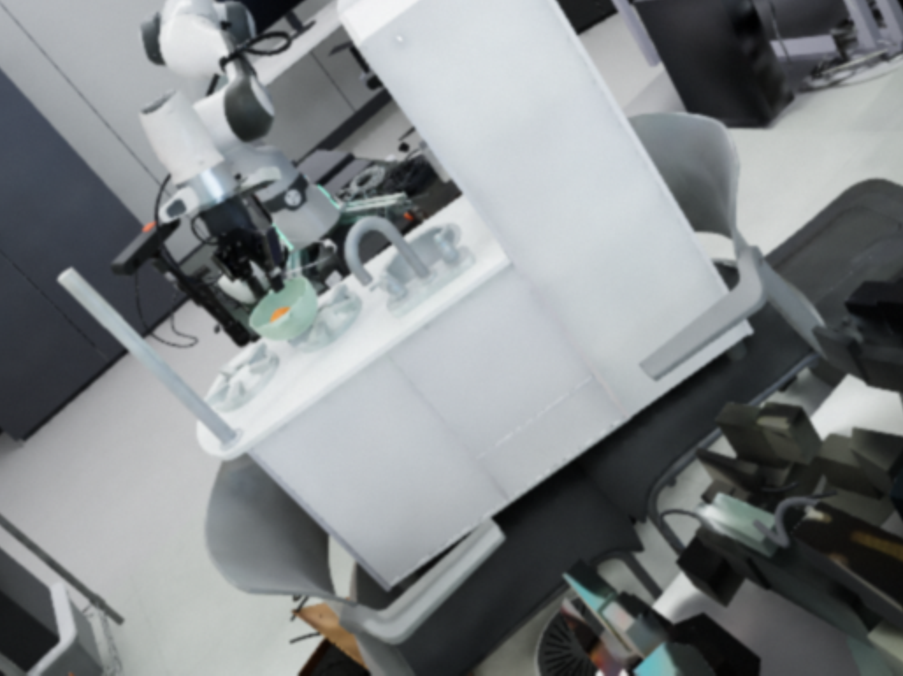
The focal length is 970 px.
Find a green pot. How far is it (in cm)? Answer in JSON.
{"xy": [296, 318], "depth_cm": 154.8}
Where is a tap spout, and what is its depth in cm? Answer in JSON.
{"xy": [406, 253], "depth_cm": 146.9}
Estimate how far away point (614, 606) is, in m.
0.98
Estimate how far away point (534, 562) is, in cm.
155.8
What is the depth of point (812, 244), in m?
2.06
